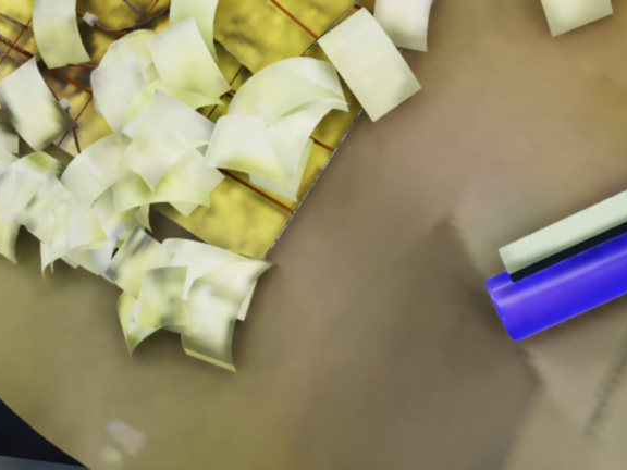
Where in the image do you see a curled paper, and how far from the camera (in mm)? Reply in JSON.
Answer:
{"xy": [29, 109], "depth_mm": 318}

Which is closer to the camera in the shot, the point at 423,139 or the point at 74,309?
the point at 423,139

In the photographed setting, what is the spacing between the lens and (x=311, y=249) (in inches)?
10.93

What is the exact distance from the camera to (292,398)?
265mm

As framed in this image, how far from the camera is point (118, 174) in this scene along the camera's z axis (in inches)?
11.52

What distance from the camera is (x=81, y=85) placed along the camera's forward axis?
329 mm

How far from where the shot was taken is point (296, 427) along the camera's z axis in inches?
10.29

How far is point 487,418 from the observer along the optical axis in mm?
243

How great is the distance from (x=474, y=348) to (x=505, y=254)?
2.9cm

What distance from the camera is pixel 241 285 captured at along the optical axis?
26.8 cm

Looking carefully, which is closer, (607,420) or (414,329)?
(607,420)

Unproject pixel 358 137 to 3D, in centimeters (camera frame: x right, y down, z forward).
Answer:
(1.4, -3.1, 28.4)

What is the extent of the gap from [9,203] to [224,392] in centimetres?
10.4

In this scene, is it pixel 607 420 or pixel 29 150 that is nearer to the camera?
pixel 607 420

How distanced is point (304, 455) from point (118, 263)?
0.282ft

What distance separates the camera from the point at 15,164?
1.035ft

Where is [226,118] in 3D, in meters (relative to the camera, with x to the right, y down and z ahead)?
(-0.028, -0.038, 0.285)

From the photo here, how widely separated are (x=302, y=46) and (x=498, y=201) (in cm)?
8.6
